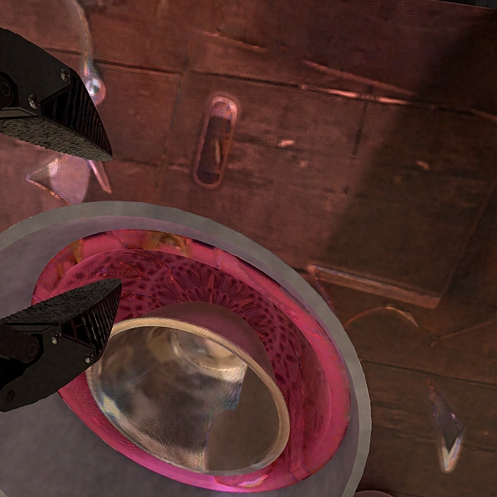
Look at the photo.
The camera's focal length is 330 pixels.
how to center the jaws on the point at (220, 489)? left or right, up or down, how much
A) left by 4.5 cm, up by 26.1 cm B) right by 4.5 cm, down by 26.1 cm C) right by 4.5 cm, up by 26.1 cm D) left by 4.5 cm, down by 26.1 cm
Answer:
B) right by 4.5 cm, down by 26.1 cm
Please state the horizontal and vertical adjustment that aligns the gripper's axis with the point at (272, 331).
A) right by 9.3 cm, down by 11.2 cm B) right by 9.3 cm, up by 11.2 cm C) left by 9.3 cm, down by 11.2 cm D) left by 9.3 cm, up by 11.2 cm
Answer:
A) right by 9.3 cm, down by 11.2 cm
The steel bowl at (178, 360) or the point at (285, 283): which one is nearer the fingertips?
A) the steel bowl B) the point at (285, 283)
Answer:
B) the point at (285, 283)
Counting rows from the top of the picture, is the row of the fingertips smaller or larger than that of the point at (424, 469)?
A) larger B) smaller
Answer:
B) smaller
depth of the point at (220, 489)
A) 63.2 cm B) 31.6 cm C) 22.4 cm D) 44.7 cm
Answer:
B) 31.6 cm
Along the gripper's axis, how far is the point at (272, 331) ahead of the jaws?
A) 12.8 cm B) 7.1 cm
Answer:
A) 12.8 cm
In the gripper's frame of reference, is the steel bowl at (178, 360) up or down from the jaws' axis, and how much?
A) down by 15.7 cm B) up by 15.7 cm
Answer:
A) down by 15.7 cm
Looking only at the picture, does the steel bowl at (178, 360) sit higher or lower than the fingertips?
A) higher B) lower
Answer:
B) lower
